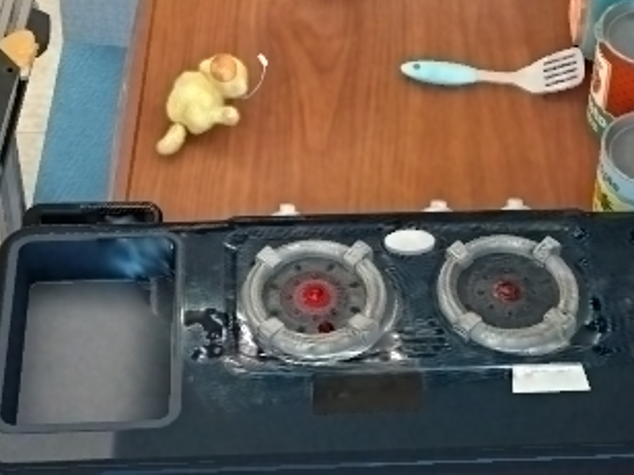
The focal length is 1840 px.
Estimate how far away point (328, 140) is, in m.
1.20
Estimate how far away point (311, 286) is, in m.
1.05
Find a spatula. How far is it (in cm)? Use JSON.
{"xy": [532, 81], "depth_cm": 124.4}
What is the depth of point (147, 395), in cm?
103.8
